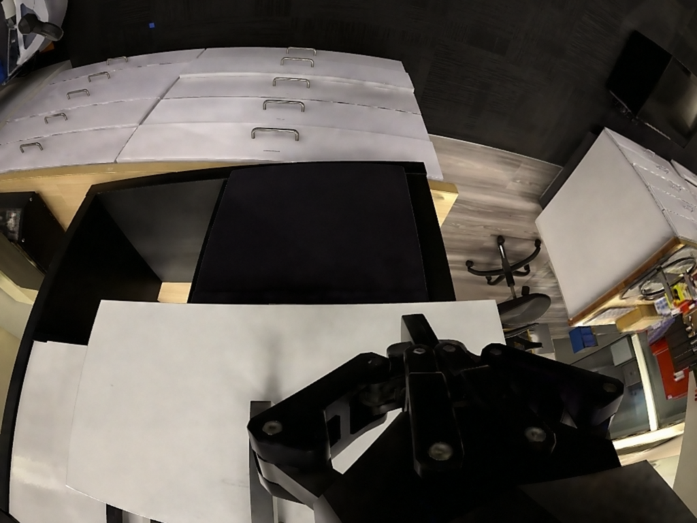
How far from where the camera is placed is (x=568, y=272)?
5.083 feet

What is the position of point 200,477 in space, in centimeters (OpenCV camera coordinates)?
(-9.3, 13.5, 15.7)

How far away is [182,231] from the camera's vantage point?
69.5cm

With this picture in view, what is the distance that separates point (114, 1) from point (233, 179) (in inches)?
48.83

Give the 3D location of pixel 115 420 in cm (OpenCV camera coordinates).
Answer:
(-16.7, 11.4, 17.0)

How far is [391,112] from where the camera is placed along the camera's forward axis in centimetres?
82.5

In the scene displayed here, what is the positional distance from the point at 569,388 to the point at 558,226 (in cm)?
198.1

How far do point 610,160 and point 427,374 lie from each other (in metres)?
1.810

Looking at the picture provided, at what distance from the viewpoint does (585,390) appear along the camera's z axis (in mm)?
81

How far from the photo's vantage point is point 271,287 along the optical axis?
1.353 ft

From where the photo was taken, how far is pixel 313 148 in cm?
68.0

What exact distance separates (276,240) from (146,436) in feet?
1.068

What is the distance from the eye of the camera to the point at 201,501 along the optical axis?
14.7cm

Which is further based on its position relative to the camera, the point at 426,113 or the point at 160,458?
the point at 426,113

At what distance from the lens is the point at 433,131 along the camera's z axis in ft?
4.887

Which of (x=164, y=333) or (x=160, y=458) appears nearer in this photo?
(x=160, y=458)

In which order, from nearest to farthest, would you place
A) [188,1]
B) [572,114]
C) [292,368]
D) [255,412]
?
[255,412] → [292,368] → [188,1] → [572,114]

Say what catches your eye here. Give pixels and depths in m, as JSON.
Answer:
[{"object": "counter drawer", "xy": [182, 110], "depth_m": 0.723}]
